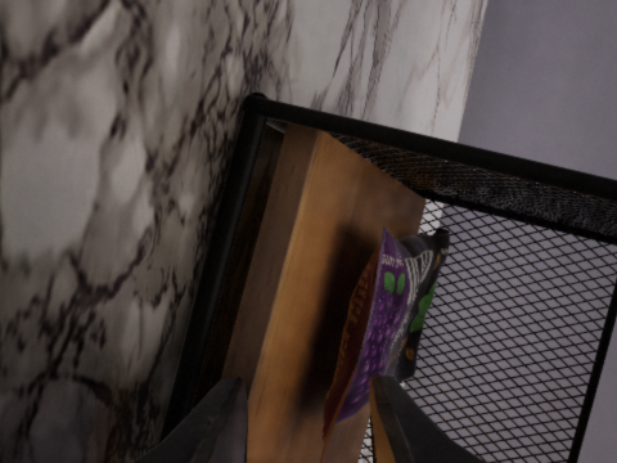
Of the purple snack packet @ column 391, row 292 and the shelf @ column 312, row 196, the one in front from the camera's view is the shelf.
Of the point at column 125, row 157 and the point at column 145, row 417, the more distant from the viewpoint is the point at column 145, row 417.
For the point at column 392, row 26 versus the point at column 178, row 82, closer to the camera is the point at column 178, row 82.
